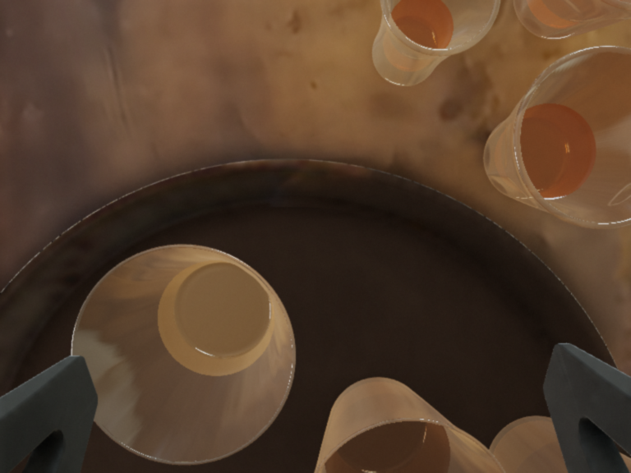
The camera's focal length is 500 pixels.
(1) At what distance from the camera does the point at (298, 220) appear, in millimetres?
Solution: Close to 256 mm.
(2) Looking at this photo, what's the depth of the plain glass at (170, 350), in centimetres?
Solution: It's roughly 23.6 cm from the lens.
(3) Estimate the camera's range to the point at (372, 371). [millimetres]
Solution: Around 261 mm.
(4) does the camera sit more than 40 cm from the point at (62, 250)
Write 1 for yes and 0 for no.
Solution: 0
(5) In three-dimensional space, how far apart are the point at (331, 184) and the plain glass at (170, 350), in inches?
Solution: Roughly 4.3 in in a straight line.
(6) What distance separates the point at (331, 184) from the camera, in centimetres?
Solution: It's 24.2 cm away.
